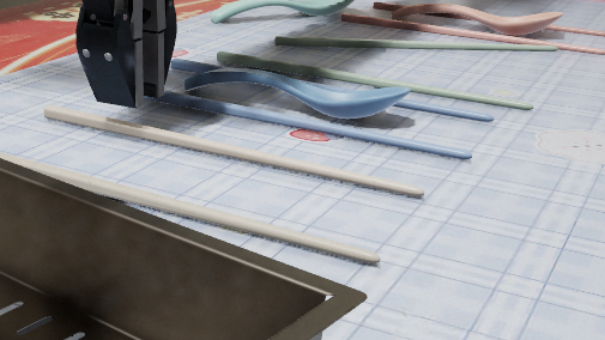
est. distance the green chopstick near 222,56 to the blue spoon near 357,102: 6.8 inches
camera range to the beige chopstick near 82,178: 16.4 inches
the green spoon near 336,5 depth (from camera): 32.7 inches
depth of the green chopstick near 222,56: 26.0 inches
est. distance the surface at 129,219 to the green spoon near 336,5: 22.5 inches
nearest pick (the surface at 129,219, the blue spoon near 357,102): the surface at 129,219
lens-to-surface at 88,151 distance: 18.6 inches
